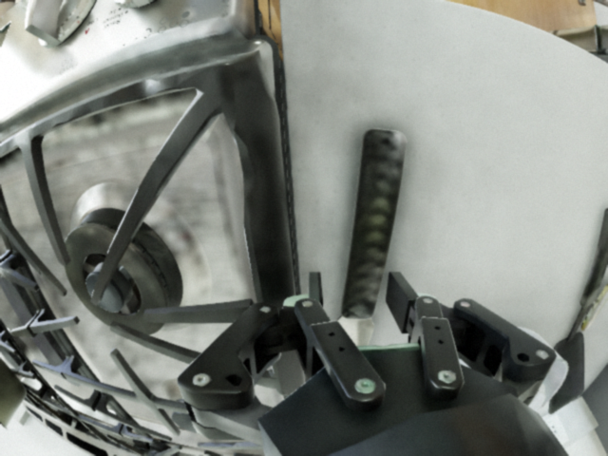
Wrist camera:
required lateral move for the surface at (485, 243) = Right
Gripper-view vertical move to the surface at (485, 243) = Up
end effector aim correction toward the surface at (539, 304) = Right 0.203 metres / down 0.047 metres
the surface at (160, 291) lateral position vs fingertips = Left 0.138 metres
Vertical TCP aim correction toward the surface at (160, 291) (wrist cam) = Down
the surface at (160, 291) ahead of fingertips along the tool axis = 0.011 metres
